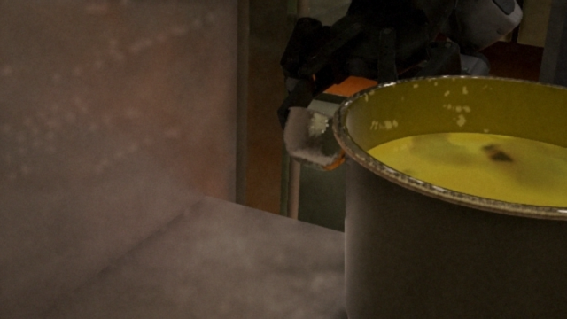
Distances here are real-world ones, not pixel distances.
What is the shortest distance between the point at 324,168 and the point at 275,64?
0.144 meters

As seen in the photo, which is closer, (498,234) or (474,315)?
(498,234)

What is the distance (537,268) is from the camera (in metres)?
0.368

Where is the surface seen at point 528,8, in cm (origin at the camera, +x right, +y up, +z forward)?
(67.3, 41.5, 218.5)

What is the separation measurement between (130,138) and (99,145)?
32mm

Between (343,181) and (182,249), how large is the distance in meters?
0.837

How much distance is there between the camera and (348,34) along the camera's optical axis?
62.3 cm

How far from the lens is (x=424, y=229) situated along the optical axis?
382mm

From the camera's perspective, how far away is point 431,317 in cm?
40.0

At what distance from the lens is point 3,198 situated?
43.4cm

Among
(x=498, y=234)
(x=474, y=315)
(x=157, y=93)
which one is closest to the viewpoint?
(x=498, y=234)

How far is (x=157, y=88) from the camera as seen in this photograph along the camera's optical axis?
54.6cm

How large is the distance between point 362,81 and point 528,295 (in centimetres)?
209.4

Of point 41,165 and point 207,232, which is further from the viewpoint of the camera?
point 207,232

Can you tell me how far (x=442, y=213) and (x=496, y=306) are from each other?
53 mm

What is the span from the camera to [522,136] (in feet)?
1.732

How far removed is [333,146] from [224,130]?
0.119 m

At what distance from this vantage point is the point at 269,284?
0.523 meters

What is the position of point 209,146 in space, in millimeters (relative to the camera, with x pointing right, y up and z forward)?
(-59, 10, 630)

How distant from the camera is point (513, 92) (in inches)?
20.51

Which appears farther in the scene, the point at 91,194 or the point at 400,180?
the point at 91,194

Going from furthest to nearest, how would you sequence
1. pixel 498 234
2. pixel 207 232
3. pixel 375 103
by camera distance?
pixel 207 232
pixel 375 103
pixel 498 234

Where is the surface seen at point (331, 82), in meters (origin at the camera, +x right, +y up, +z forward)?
(0.038, 0.061, 0.632)
